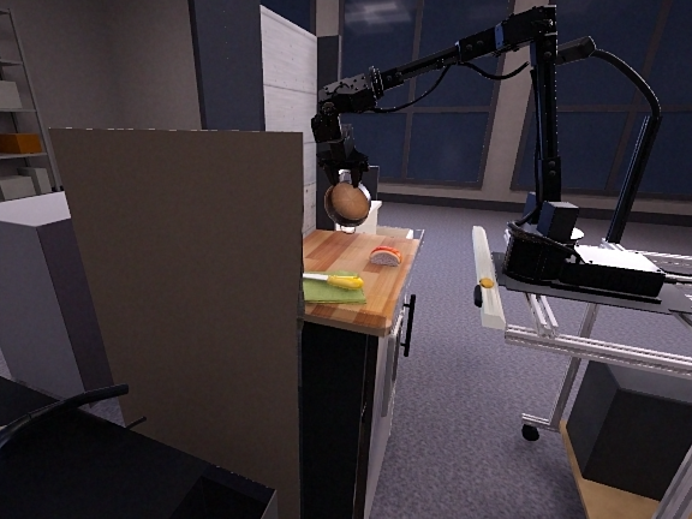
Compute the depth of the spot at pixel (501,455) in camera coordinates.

Maybe 1004 mm.

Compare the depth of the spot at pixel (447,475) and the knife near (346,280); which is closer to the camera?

That's the knife near (346,280).

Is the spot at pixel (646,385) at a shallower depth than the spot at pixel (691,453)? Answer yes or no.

No

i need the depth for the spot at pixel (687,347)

1559 mm or so.

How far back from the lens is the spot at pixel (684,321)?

Around 538 mm.

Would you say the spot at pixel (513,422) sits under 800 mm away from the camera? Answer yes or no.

No

